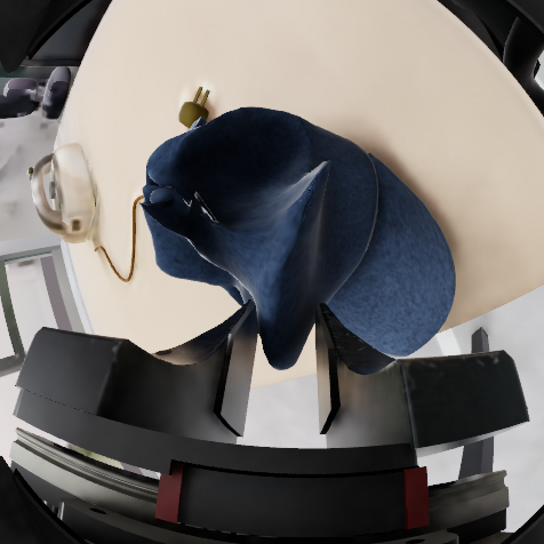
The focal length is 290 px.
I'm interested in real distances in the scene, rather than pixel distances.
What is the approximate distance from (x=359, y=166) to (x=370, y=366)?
0.140 m

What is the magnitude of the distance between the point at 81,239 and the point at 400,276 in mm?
674

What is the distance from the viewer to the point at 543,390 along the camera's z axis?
0.618 metres

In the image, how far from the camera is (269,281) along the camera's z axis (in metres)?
0.103

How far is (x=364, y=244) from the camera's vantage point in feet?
0.571

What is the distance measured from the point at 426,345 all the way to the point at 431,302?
0.870m

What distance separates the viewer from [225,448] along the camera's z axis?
2.8 cm

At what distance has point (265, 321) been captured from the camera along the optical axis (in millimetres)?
115

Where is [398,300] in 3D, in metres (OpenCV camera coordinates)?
(0.082, 0.019, 0.176)

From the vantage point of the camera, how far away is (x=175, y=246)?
170mm

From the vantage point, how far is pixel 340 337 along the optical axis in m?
0.095

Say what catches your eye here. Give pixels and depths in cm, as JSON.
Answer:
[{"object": "steam iron", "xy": [80, 214], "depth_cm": 51.1}, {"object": "navy blue cap", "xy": [206, 188], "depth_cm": 14.4}]

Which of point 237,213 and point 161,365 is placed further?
point 237,213

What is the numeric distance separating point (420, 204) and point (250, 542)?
19.7cm

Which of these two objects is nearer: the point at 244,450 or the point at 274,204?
the point at 244,450

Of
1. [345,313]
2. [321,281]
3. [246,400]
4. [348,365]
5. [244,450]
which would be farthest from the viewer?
[345,313]

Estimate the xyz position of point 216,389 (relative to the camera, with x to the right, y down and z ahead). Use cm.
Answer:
(-1.7, 3.6, 8.3)

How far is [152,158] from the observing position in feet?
0.441
